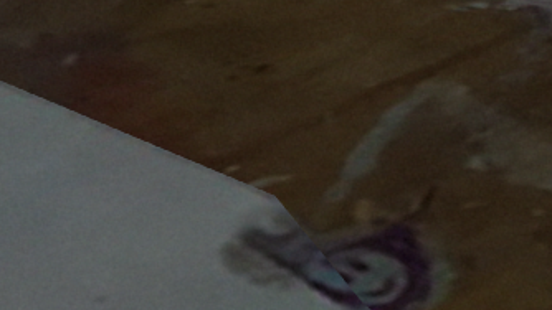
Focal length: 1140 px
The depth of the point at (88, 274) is 6 inches.
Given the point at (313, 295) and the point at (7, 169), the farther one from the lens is the point at (7, 169).
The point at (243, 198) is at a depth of 6 inches.
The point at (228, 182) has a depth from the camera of 6 inches.
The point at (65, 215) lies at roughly 6 inches from the camera.
